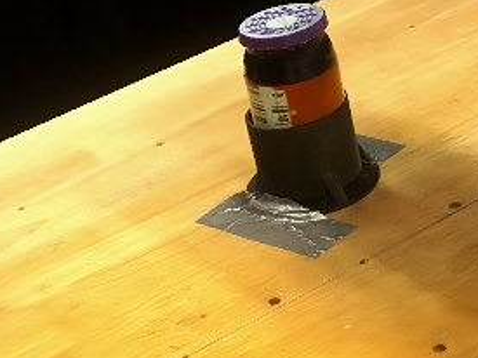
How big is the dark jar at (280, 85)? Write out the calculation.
True size ≈ 7.1 cm
Edge pixels: (246, 93), (340, 72)
Size in pixels = √((340 − 246)² + (93 − 72)²) = 96 px
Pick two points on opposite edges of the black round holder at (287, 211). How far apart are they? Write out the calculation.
True size ≈ 10.8 cm
Edge pixels: (271, 245), (333, 111)
Size in pixels = √((333 − 271)² + (245 − 111)²) = 148 px
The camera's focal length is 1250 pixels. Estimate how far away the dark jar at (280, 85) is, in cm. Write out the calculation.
Depth = focal length × true size / size in pixels = 1250 × 7.1 / 96 = 92.4 cm
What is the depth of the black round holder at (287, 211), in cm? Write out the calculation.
Depth = focal length × true size / size in pixels = 1250 × 10.8 / 148 = 91.2 cm
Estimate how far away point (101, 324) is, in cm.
87.6
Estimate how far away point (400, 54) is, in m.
1.160
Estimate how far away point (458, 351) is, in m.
0.759
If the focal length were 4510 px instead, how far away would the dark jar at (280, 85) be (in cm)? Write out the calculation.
Depth = focal length × true size / size in pixels = 4510 × 7.1 / 96 = 333.6 cm
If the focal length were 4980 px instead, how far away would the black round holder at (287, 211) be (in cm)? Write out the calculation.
Depth = focal length × true size / size in pixels = 4980 × 10.8 / 148 = 363.4 cm
